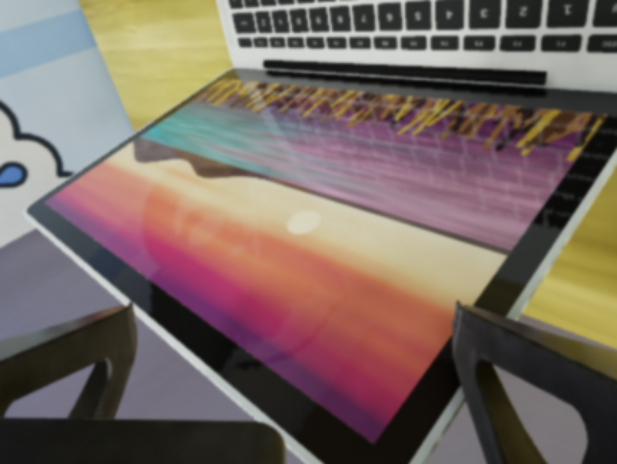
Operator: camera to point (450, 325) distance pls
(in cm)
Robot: 14.4 centimetres
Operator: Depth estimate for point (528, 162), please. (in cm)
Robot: 19.0 centimetres
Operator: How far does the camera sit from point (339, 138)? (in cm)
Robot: 24.9 centimetres
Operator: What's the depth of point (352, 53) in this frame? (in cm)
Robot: 29.8 centimetres
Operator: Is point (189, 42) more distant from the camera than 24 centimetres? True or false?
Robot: true
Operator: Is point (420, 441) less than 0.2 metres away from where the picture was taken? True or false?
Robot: true
